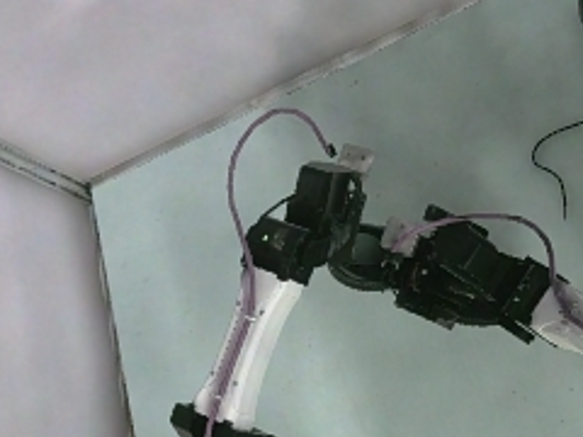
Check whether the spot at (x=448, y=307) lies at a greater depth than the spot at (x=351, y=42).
no

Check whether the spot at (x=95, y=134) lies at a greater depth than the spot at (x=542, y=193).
yes

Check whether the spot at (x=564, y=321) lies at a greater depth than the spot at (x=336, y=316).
no

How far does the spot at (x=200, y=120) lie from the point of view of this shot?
6.4 feet

